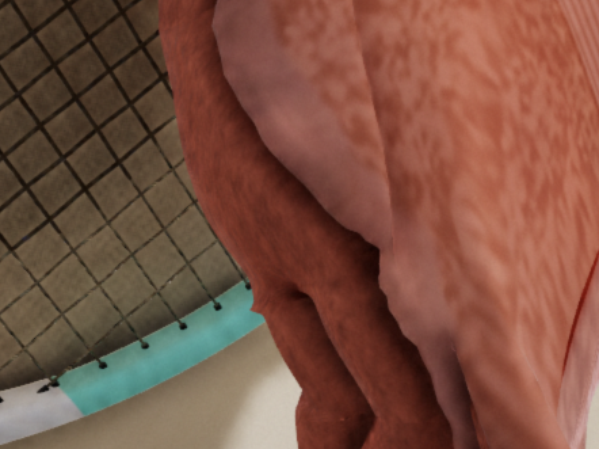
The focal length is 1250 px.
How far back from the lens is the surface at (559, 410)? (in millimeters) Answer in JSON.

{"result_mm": 158}

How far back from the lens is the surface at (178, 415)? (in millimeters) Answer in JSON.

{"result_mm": 454}

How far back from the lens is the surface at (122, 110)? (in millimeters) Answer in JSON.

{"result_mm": 395}

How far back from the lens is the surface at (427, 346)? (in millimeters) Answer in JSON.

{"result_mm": 153}

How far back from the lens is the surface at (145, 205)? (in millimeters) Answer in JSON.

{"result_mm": 424}

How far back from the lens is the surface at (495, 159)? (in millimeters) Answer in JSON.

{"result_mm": 169}

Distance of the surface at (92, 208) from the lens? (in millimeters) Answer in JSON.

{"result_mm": 415}

